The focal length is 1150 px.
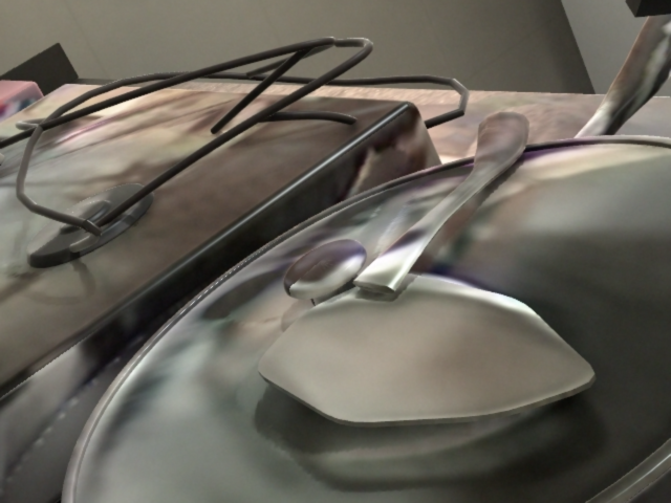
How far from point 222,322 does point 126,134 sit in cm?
47.0

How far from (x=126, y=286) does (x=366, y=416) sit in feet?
1.035

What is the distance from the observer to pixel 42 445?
0.641m

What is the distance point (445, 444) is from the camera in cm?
39.6

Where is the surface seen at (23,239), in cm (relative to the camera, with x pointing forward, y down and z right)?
(84.8, -0.9, -23.0)

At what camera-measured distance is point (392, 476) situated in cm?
39.5

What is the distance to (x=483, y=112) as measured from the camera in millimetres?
928

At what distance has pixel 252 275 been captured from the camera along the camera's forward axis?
0.596 metres

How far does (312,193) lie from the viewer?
71.2 cm

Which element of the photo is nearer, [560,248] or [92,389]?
[560,248]

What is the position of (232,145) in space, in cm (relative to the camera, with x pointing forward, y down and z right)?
(82.6, -7.6, -7.4)

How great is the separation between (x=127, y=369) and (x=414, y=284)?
0.574 feet

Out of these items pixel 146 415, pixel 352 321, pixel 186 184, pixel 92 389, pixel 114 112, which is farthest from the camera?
pixel 114 112

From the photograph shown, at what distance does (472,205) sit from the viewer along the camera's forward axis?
534mm

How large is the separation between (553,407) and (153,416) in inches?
7.59

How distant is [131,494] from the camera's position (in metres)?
0.466

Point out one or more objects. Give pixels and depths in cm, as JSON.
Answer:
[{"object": "pan turner", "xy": [513, 365], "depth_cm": 39.5}]

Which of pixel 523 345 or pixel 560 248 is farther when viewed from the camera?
pixel 560 248
